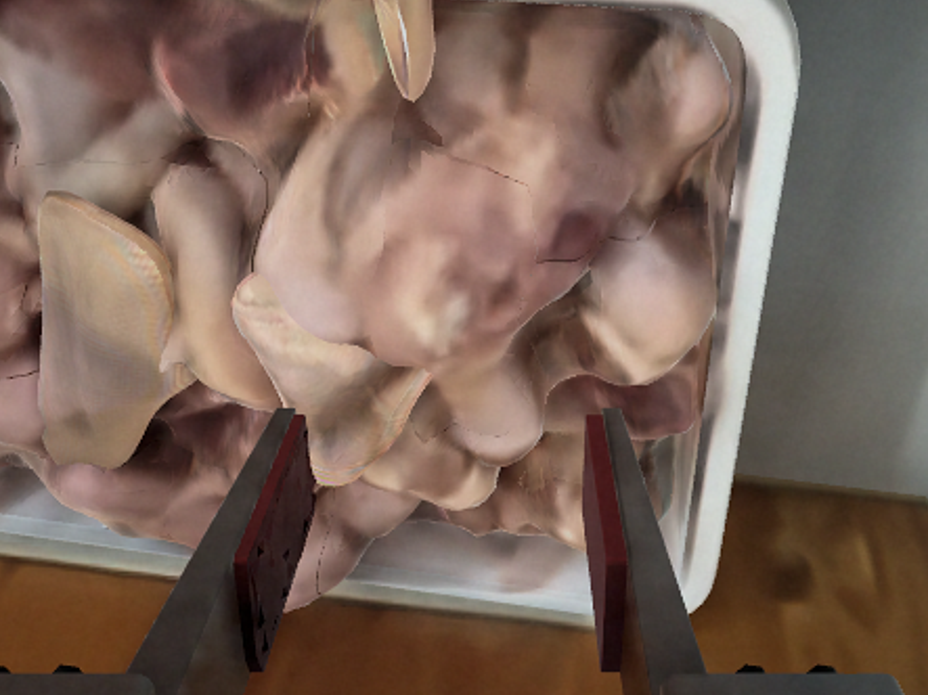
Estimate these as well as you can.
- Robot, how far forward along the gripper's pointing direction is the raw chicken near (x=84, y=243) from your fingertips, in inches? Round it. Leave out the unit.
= 5
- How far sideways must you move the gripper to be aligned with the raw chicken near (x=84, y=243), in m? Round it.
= 0.12 left
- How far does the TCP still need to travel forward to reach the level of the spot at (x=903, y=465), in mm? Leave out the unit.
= 235
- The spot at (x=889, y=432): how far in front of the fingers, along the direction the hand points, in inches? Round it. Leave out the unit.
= 9
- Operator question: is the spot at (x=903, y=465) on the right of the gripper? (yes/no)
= yes
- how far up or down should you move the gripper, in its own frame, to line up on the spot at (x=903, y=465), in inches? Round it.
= 6 down
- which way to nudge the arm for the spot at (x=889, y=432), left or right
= right
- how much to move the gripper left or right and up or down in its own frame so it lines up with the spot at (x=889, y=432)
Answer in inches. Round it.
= 7 right and 5 down
